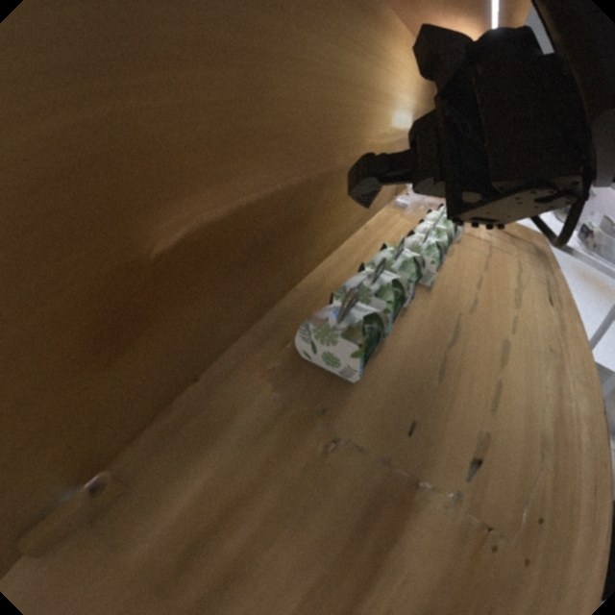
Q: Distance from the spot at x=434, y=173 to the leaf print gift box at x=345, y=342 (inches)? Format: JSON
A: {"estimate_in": 6.1}
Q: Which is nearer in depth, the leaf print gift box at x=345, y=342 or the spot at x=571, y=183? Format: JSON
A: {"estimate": "spot at x=571, y=183"}
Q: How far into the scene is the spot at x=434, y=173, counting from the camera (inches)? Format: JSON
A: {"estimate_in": 6.7}
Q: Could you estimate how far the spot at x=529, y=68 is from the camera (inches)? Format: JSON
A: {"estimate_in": 2.7}
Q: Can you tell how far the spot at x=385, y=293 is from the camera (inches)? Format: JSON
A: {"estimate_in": 11.5}
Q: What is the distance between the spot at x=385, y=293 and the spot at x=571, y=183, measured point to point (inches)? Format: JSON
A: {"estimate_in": 8.7}
